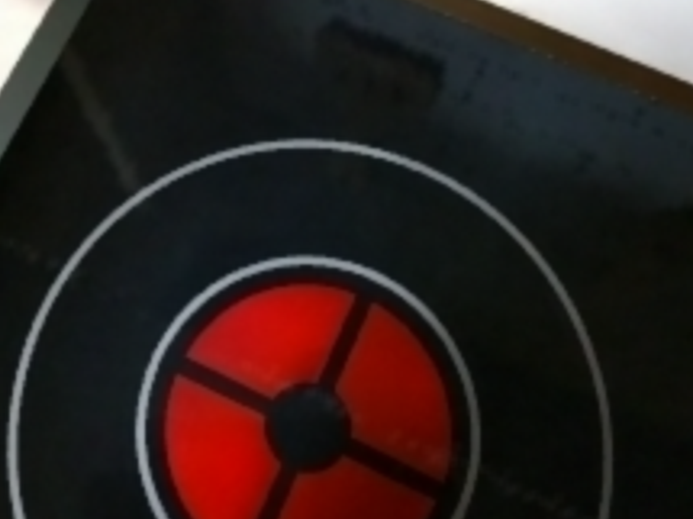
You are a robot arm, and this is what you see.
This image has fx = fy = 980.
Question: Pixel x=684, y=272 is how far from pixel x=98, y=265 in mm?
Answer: 109 mm.

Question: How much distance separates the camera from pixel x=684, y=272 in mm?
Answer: 191 mm.

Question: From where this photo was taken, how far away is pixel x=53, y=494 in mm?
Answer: 174 mm.

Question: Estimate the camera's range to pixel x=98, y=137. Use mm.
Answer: 187 mm.

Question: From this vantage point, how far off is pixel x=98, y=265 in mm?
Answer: 182 mm.

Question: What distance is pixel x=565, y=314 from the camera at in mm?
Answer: 187 mm.

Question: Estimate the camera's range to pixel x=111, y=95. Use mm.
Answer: 189 mm.

